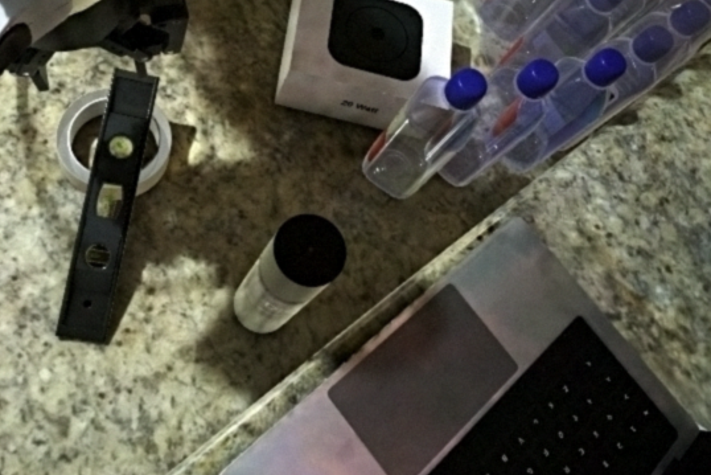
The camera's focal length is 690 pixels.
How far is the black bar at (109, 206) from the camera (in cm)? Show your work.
True size ≈ 3.9 cm
Endpoints: (84, 201), (131, 211)
Size in pixels = √((131 - 84)² + (211 - 201)²) = 48 px
Distance from the camera = focal length · true size / size in pixels = 690 · 3.9 / 48 = 56.1 cm
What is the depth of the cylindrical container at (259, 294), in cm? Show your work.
True size ≈ 4.8 cm
Endpoints: (243, 280), (287, 320)
Size in pixels = √((287 - 243)² + (320 - 280)²) = 59 px
Distance from the camera = focal length · true size / size in pixels = 690 · 4.8 / 59 = 56.1 cm
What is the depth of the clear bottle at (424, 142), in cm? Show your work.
True size ≈ 6.2 cm
Endpoints: (393, 117), (447, 161)
Size in pixels = √((447 - 393)² + (161 - 117)²) = 70 px
Distance from the camera = focal length · true size / size in pixels = 690 · 6.2 / 70 = 61.1 cm
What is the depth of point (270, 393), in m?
0.487
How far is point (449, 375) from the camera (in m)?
0.500
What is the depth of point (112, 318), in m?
0.580
